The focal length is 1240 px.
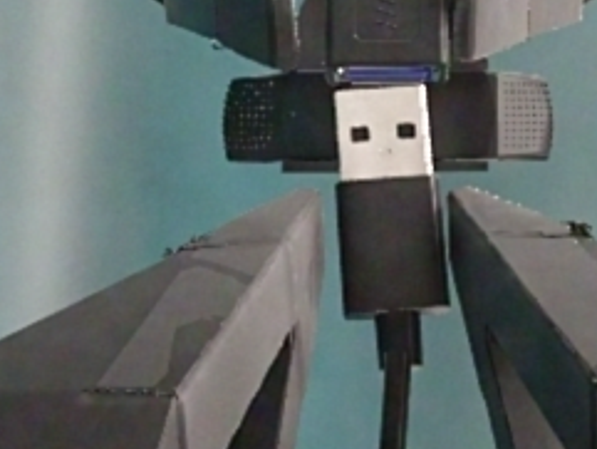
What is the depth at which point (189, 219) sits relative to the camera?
0.64 m

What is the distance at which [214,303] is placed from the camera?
0.12 meters

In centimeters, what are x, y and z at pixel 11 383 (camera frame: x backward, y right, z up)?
(-9.9, -2.2, -1.2)

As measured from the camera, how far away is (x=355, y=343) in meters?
0.64

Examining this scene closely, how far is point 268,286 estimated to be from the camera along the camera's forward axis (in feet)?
0.43

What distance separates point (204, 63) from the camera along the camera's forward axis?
2.175 feet

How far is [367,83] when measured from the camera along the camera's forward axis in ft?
0.57

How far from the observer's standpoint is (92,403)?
9.5 centimetres

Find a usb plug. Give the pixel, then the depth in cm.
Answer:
(395, 261), 16.0 cm

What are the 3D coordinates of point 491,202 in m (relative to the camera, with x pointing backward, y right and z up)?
(-0.153, 0.024, 0.003)

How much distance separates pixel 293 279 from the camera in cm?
14.5
